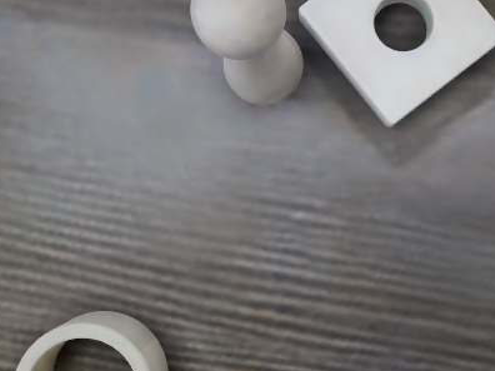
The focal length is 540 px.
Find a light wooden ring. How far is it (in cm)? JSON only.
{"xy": [141, 342], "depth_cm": 15.5}
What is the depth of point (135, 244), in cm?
16.7
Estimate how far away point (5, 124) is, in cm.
16.8
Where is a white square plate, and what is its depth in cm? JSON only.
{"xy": [463, 20], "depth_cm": 15.6}
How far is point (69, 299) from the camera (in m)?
0.167
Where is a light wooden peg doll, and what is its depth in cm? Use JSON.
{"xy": [245, 14], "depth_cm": 10.7}
